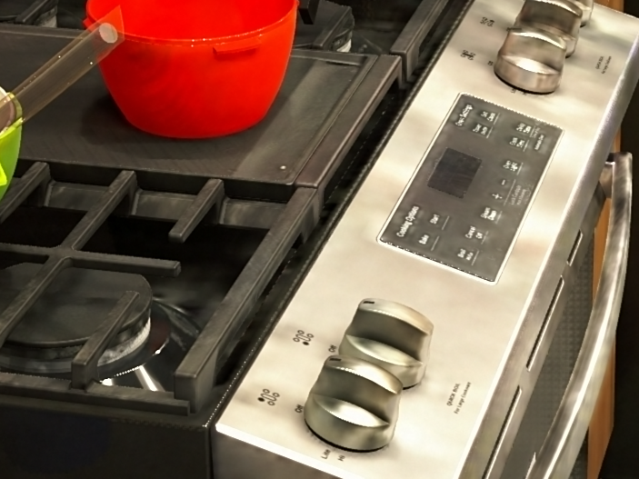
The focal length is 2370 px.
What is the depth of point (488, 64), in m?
1.761
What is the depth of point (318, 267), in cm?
143.4
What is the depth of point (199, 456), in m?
1.268
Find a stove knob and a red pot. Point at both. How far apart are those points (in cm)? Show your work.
Stove knob: pixel (357, 399), depth ≈ 127.6 cm
Red pot: pixel (184, 37), depth ≈ 165.4 cm
Gap in the image plane ≈ 24.7 cm
Depth gap = 165.4 - 127.6 = 37.8 cm
Straight-line distance = √(gap in the image plane² + depth gap²) = √(24.7² + 37.8²) = 45.2 cm
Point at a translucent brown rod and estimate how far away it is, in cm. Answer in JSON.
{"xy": [94, 40], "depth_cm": 131.1}
